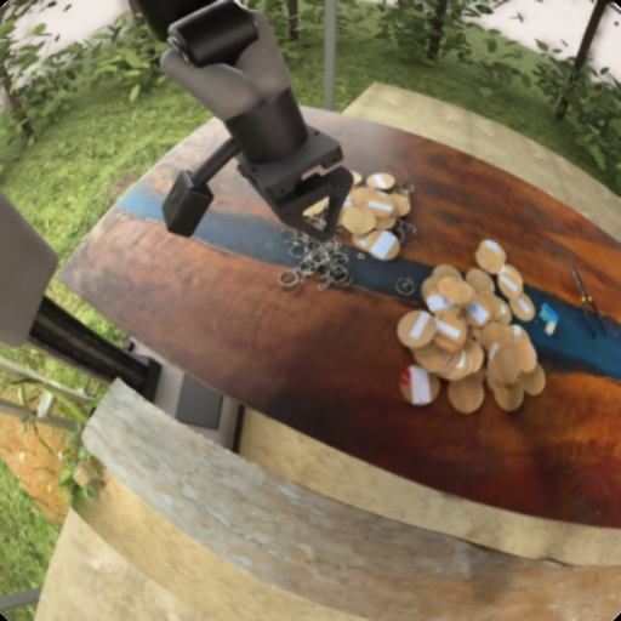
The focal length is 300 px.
Input: camera to the tan round tag located at x=422, y=329 distance pls
Use a full sentence.
Output: From the lens, the tan round tag located at x=422, y=329 is about 345 mm away.
Input: camera to the plain tan tag located at x=463, y=388 distance pls
Use a full sentence.
Output: From the lens, the plain tan tag located at x=463, y=388 is about 324 mm away.
Input: camera to the spot at x=250, y=315 distance pls
Use a full sentence.
Output: From the lens, the spot at x=250, y=315 is about 377 mm away.
Input: camera to the spot at x=223, y=188 distance pls
Use a full sentence.
Output: From the lens, the spot at x=223, y=188 is about 491 mm away.
